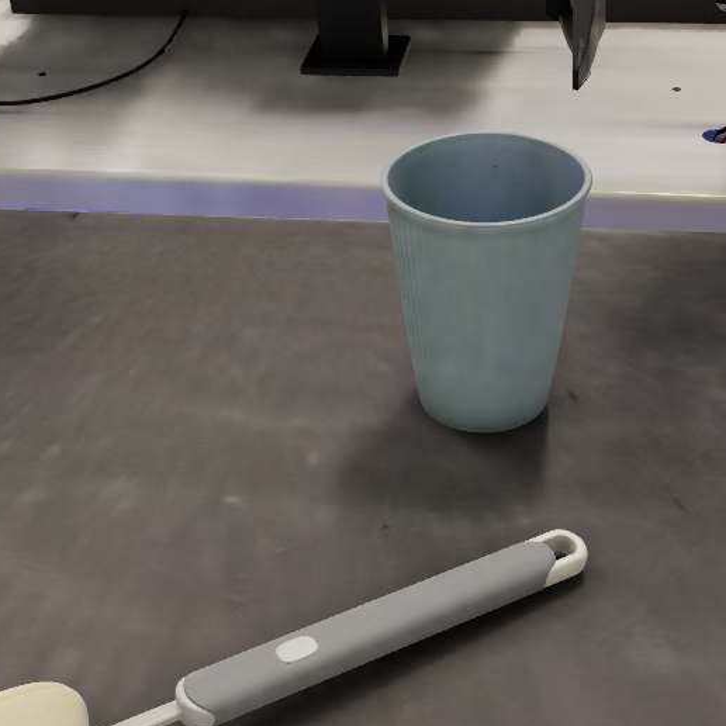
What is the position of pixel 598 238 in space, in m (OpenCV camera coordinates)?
(0.122, -0.064, 0.719)

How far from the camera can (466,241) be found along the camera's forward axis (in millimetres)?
518

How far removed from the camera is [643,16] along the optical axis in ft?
3.149

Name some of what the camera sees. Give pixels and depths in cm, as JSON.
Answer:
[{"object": "blue cup", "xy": [470, 351], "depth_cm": 55.2}]

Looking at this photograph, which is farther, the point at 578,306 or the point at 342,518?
the point at 578,306

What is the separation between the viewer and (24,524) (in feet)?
1.784

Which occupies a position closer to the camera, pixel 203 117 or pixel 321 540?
pixel 321 540

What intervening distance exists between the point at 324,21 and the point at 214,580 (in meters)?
0.496

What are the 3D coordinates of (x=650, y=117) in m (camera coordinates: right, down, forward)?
(0.173, -0.147, 0.837)

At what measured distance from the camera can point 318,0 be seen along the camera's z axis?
89.0 cm

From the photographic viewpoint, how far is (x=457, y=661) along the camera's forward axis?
47.1 centimetres

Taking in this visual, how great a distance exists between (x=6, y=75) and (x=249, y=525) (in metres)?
0.521

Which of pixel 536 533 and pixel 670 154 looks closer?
pixel 536 533

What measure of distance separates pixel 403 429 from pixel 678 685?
0.175 m

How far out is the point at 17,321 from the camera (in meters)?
0.676

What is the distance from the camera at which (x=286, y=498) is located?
550 mm

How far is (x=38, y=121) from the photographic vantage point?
0.875 metres

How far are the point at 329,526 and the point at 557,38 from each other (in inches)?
20.53
